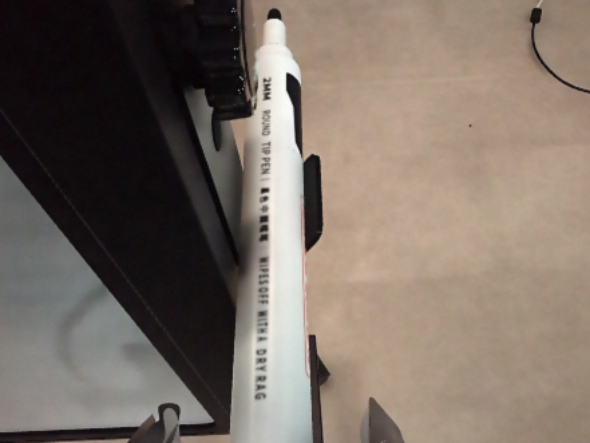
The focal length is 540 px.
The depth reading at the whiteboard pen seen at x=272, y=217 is 12 centimetres.
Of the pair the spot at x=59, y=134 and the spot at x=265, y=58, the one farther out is the spot at x=265, y=58.
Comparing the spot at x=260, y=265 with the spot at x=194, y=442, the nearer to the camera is the spot at x=260, y=265.
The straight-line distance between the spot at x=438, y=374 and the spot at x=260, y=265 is 90 centimetres.
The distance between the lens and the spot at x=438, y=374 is 94 centimetres.
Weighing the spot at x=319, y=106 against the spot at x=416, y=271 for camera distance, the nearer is the spot at x=416, y=271.
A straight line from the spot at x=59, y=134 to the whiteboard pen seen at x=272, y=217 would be 5 centimetres long.
